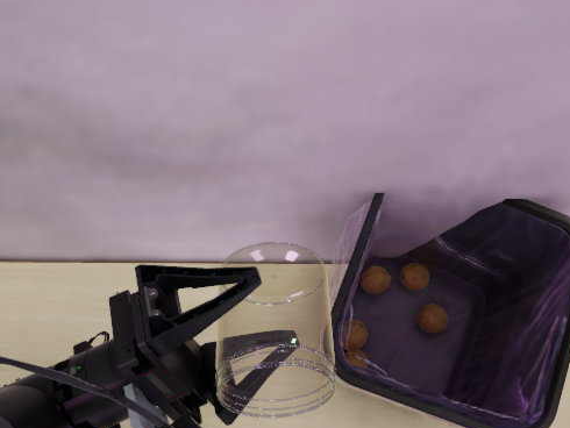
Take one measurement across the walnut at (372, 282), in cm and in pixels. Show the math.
Actual size ≈ 3.5 cm
Endpoints: (365, 290), (385, 269)
Size in pixels = sqrt((385 - 365)^2 + (290 - 269)^2) = 29 px
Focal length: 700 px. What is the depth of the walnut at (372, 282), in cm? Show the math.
Depth = focal length * actual size / size in pixels = 700 * 3.5 / 29 = 84.5 cm
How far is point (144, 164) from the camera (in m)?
0.53
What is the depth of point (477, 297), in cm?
88.6
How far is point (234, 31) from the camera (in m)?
0.36
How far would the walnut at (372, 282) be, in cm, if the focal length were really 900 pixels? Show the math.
Depth = focal length * actual size / size in pixels = 900 * 3.5 / 29 = 108.6 cm
